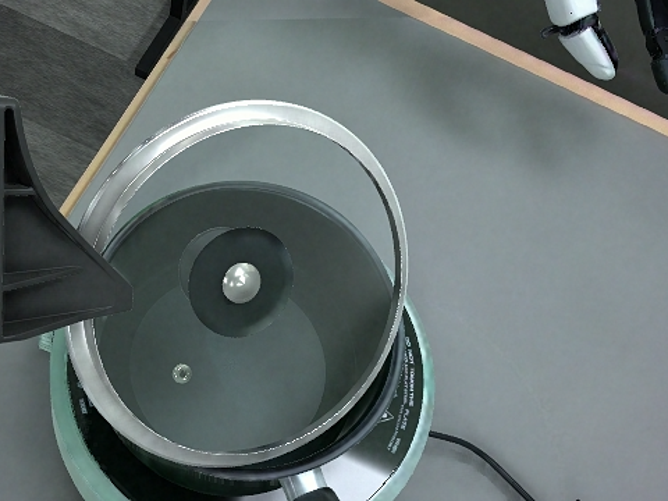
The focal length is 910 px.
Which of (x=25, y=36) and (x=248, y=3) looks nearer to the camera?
(x=248, y=3)

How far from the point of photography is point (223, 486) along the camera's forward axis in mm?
531

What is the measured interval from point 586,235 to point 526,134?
0.113 meters

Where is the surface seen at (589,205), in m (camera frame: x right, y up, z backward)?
(0.232, 0.041, -0.840)

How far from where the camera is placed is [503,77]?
88.8 centimetres

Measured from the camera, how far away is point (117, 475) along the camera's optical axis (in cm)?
55.4

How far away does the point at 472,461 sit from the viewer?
699 mm

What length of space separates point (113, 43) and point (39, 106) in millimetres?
205

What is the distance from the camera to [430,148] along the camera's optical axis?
2.715ft

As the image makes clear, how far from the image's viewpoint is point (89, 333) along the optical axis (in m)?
0.427

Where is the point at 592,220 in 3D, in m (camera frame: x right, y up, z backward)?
(0.233, 0.027, -0.833)

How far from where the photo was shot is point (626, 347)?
780mm

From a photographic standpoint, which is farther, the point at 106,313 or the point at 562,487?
the point at 562,487

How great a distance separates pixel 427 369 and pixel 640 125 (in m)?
0.404

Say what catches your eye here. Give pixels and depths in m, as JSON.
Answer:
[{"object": "clear glass pot lid", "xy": [319, 256], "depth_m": 0.504}]

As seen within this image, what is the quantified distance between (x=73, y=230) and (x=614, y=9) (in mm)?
1210

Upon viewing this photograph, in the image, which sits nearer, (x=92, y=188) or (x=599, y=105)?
(x=92, y=188)

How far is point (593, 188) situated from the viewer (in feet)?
2.791
